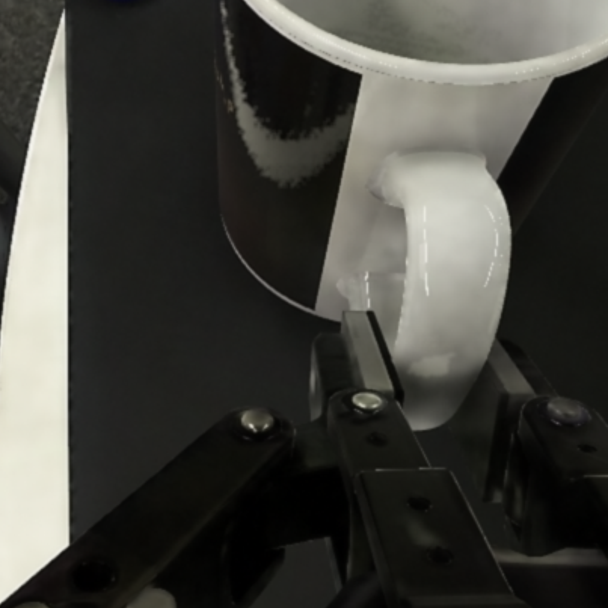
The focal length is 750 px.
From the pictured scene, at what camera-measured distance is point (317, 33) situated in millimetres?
124

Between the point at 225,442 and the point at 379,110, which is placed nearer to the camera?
the point at 225,442

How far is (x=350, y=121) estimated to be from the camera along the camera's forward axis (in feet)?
0.450

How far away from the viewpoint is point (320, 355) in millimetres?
151

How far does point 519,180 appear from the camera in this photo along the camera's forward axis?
0.521 feet

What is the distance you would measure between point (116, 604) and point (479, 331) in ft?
0.252

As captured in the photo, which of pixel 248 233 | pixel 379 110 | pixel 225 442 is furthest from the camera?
pixel 248 233

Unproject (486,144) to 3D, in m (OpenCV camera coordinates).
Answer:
(0.033, -0.030, 0.141)

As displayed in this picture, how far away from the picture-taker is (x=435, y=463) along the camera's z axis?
0.243 meters

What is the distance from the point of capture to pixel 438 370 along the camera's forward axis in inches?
5.53

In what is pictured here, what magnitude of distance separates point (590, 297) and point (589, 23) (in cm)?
10.5

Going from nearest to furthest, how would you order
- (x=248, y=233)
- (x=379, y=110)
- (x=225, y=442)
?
(x=225, y=442), (x=379, y=110), (x=248, y=233)

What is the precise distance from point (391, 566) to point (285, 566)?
0.160m

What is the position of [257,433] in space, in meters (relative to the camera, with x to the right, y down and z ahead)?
(-0.007, 0.019, 0.115)

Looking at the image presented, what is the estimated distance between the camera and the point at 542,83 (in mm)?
128

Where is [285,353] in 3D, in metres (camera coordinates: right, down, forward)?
(-0.006, 0.016, 0.243)

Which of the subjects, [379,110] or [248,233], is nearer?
[379,110]

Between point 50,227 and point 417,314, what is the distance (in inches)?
6.18

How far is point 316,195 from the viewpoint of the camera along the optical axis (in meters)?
0.162

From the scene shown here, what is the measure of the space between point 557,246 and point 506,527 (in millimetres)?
140

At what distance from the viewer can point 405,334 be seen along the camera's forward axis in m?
0.135

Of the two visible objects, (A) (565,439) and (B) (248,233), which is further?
(B) (248,233)
